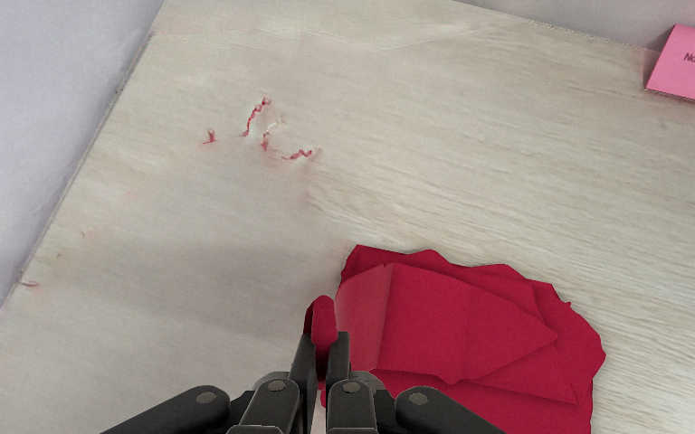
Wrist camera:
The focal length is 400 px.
Question: Find the distance between the spot at [528, 238] and the camera. (in meters)
Answer: 0.322 meters

Question: Which sits further from the lens, the spot at [268, 382] or the spot at [141, 344]?
Answer: the spot at [141, 344]

Question: Range to the spot at [121, 363] in meters?
Answer: 0.308 meters

Question: Could you work out the distance between the spot at [642, 73] and the spot at [141, 344] in meters?
Answer: 0.484 meters

